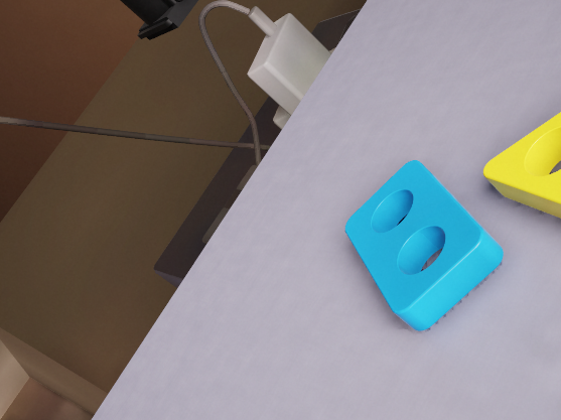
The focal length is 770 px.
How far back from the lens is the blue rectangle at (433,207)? 175 mm.
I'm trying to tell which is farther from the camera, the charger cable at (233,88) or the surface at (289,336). The charger cable at (233,88).
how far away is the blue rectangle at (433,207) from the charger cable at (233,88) 375 mm.
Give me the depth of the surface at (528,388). 136 mm.
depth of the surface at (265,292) 225 mm.
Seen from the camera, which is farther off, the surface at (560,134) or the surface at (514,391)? The surface at (560,134).
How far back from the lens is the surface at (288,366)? 193 mm.
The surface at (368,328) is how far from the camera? 179 mm.
